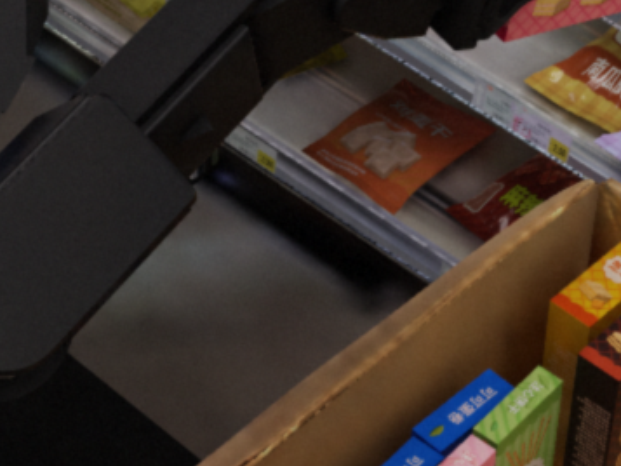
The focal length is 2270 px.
(1) Is pixel (192, 190) less than 0.5 m out from the lens?
Solution: No.
(2) Between pixel (51, 280) and pixel (7, 449), what's closest to the camera? Reply in plain English.
Solution: Checking pixel (51, 280) against pixel (7, 449), the one with less depth is pixel (51, 280).
(3) Report the depth value at pixel (353, 18). Roughly is fine. Reply in plain English.
Solution: The camera's distance to pixel (353, 18) comes out to 1.4 m.
(4) farther from camera: pixel (75, 412) or pixel (235, 101)? Reply in plain English.
Solution: Of pixel (75, 412) and pixel (235, 101), the more remote from the camera is pixel (75, 412).
(5) distance from camera to pixel (487, 32)? Roughly is fine. Reply in plain English.
Solution: In this image, the depth of pixel (487, 32) is roughly 1.4 m.
